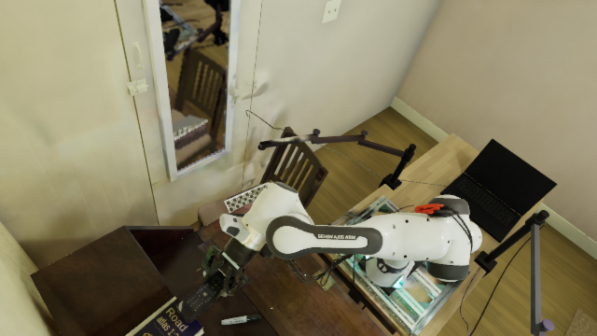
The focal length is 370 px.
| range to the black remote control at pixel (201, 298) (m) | 0.96 |
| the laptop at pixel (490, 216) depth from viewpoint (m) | 1.87 |
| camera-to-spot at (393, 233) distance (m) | 0.85 |
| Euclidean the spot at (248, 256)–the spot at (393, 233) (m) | 0.36 |
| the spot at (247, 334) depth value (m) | 1.27 |
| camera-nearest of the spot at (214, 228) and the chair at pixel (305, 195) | spot at (214, 228) |
